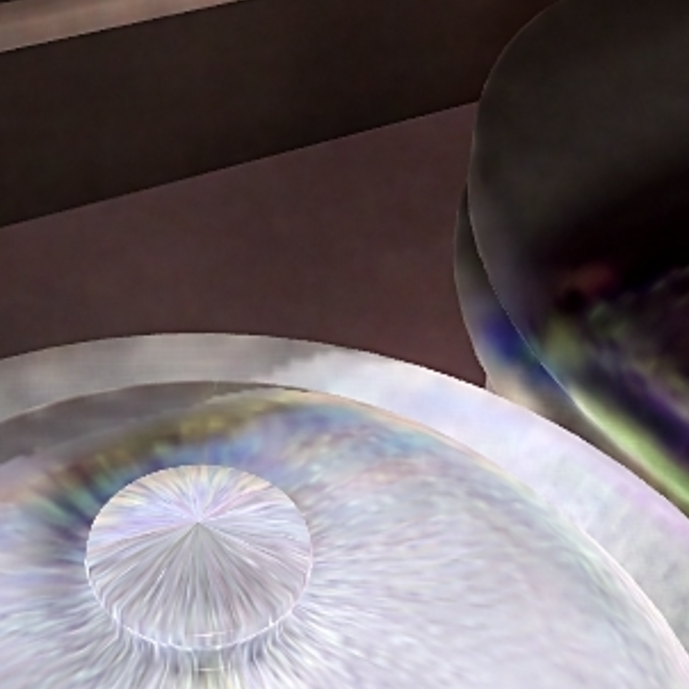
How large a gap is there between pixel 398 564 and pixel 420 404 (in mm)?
73

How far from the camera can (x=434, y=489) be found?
0.735 ft

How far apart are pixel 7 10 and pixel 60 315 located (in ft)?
0.404

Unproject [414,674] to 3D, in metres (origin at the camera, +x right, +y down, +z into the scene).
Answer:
(0.009, 0.044, 0.192)

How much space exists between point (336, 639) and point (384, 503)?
31mm

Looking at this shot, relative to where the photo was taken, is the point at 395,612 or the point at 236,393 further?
the point at 236,393

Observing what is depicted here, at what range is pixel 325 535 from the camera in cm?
20.8

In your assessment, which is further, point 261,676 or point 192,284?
point 192,284

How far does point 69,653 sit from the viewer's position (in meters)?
0.187

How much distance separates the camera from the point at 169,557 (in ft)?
0.594

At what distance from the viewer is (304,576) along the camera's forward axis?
0.603 feet

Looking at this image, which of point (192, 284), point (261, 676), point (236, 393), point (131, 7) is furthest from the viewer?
point (192, 284)

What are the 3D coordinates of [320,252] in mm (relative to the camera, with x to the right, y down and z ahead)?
(-10, -40, 595)

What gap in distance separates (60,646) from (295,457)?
5.3 cm

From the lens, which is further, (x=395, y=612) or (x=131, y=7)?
(x=131, y=7)

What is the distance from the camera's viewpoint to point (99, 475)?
218mm

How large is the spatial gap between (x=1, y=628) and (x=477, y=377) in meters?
0.363

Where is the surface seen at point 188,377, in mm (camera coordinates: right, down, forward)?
(-32, 7, 281)

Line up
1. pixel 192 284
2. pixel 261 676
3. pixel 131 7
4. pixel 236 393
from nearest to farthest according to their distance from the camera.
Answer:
pixel 261 676, pixel 236 393, pixel 131 7, pixel 192 284

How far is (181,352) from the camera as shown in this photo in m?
0.281

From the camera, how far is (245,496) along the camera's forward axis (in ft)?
0.628

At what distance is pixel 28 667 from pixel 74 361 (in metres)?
0.099

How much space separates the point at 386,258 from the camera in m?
0.594
